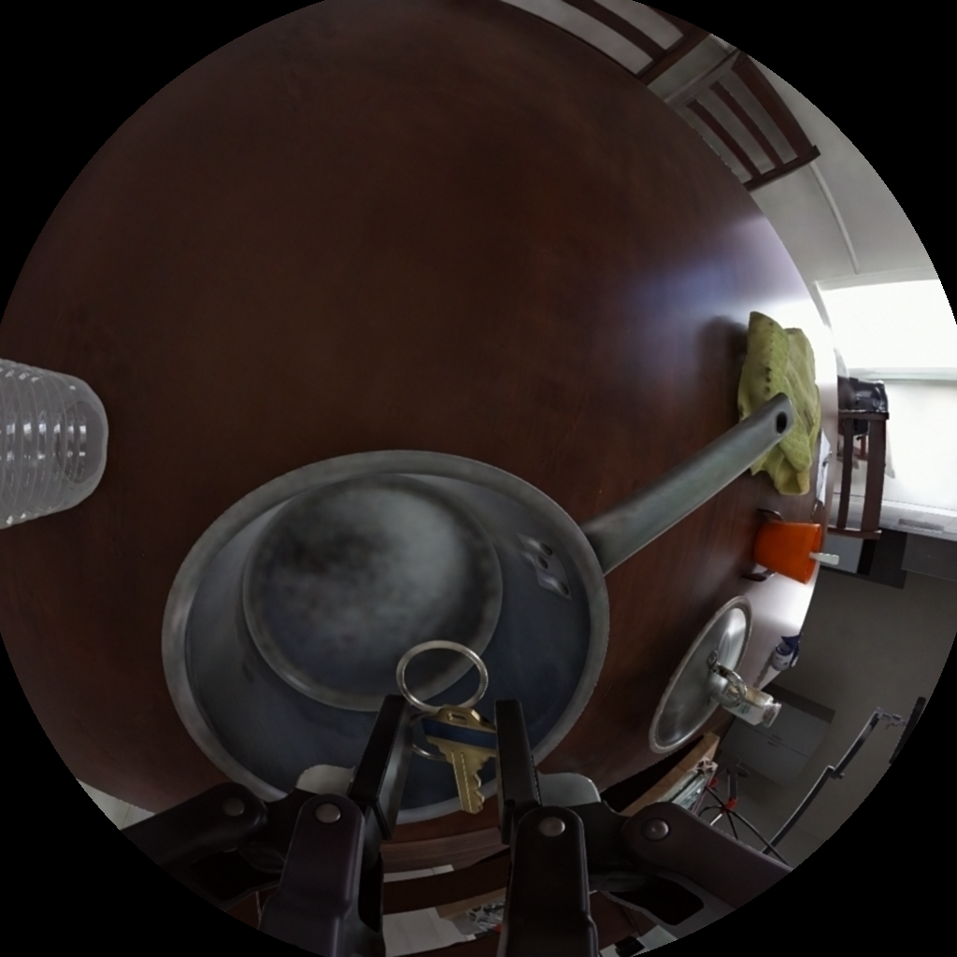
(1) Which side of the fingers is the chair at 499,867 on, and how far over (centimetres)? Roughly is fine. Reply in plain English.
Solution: The lateral offset of the chair at 499,867 from the gripper fingertips is 3 cm to the right.
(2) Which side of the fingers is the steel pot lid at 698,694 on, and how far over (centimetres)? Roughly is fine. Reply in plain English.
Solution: The lateral offset of the steel pot lid at 698,694 from the gripper fingertips is 23 cm to the right.
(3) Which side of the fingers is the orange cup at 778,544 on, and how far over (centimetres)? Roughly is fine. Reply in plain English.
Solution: The lateral offset of the orange cup at 778,544 from the gripper fingertips is 37 cm to the right.
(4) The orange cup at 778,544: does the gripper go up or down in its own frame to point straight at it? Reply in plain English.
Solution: In the tool frame, the vertical direction toward the orange cup at 778,544 is down.
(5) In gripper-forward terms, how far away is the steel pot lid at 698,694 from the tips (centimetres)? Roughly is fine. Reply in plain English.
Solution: The approach depth from the fingertips to the steel pot lid at 698,694 is about 16 cm.
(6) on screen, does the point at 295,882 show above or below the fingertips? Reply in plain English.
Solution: In the picture, the point at 295,882 is below the fingertips.
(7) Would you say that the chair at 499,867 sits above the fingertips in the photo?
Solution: No.
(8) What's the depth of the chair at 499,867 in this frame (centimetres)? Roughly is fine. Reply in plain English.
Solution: The chair at 499,867 appears at a camera distance of 20 cm.
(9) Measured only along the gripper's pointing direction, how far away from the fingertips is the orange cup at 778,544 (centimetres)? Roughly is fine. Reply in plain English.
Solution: Projected onto the approach axis, the distance from the fingertips to the orange cup at 778,544 comes to 22 cm.
